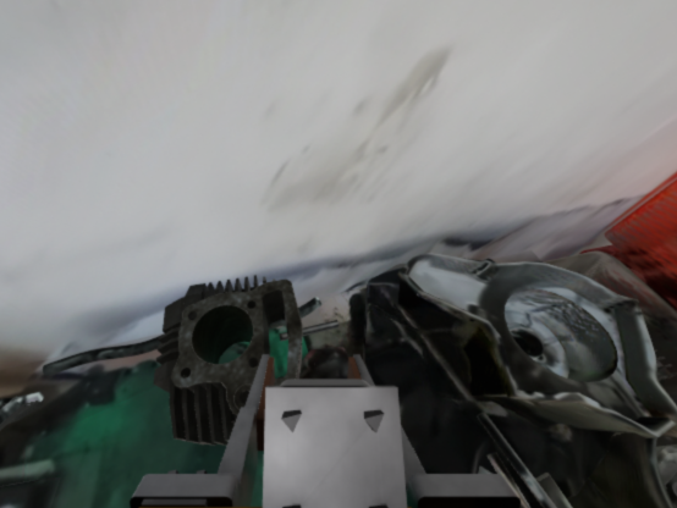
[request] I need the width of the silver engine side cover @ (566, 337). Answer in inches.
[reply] Looks like 5.4 in.
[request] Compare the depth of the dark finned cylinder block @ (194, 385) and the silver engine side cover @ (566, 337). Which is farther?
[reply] The silver engine side cover is more distant.
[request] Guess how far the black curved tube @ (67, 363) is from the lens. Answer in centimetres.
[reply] Approximately 32.1 cm.
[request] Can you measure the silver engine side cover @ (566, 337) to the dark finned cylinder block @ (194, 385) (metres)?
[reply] My estimate is 0.354 m.
